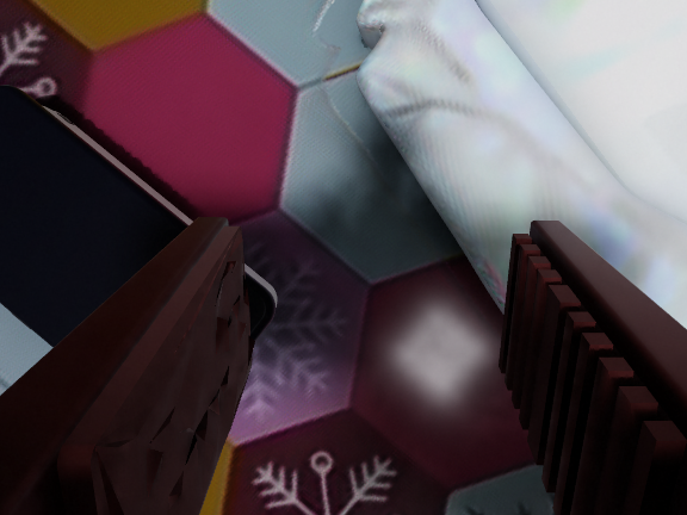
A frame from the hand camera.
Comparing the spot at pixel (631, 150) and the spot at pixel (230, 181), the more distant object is the spot at pixel (230, 181).
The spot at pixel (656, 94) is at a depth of 19 cm.
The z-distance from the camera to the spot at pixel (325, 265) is 26 cm.
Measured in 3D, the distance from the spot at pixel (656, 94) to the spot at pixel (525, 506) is 18 cm.
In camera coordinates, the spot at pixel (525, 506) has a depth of 25 cm.
